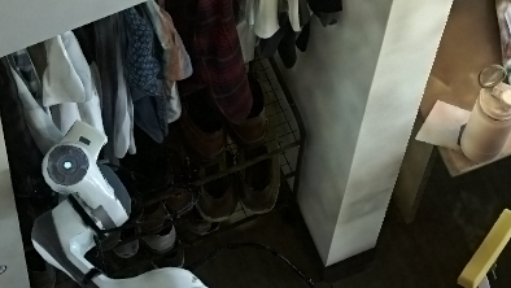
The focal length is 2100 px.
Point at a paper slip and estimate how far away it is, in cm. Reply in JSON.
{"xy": [442, 134], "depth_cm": 444.2}
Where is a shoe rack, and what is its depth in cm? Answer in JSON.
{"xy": [234, 169], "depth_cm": 461.8}
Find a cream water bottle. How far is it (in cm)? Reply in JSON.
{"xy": [489, 126], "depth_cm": 424.5}
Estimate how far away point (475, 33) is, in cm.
455.0
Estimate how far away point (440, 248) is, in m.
5.138
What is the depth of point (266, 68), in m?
4.822
